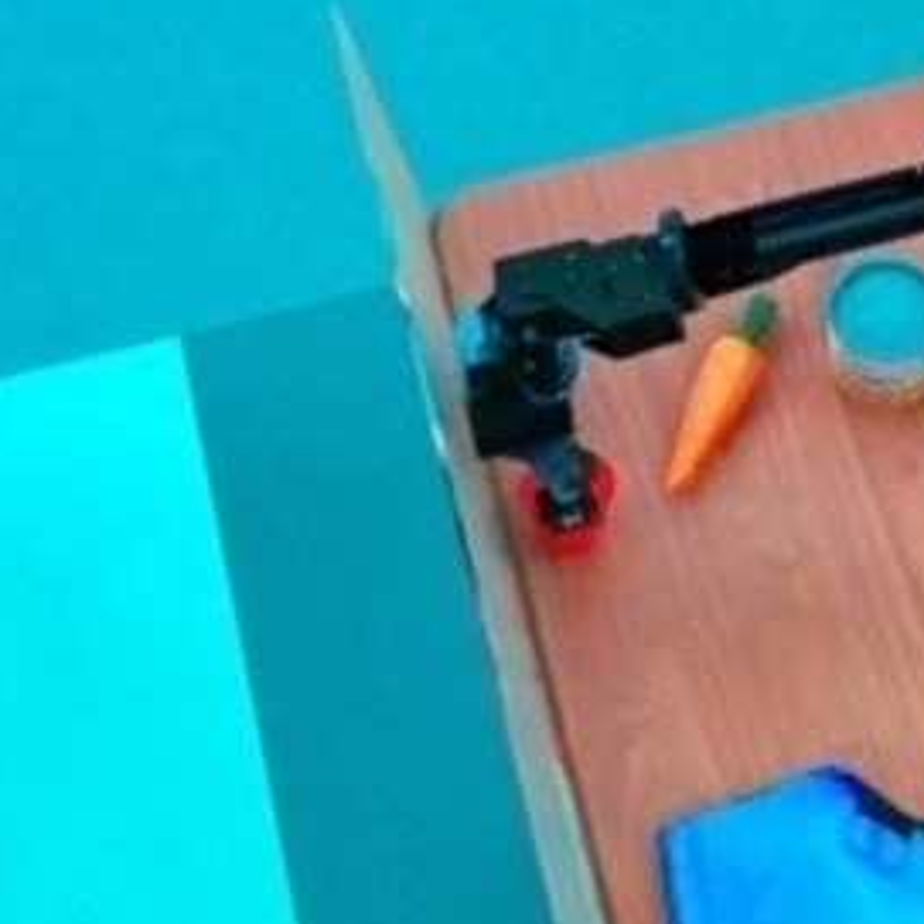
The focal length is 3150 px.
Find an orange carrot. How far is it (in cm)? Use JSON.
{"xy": [724, 369], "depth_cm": 167.9}
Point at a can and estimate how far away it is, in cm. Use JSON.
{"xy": [847, 366], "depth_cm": 167.2}
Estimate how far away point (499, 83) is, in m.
2.686
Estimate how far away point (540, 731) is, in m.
1.543
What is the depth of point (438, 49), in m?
2.708
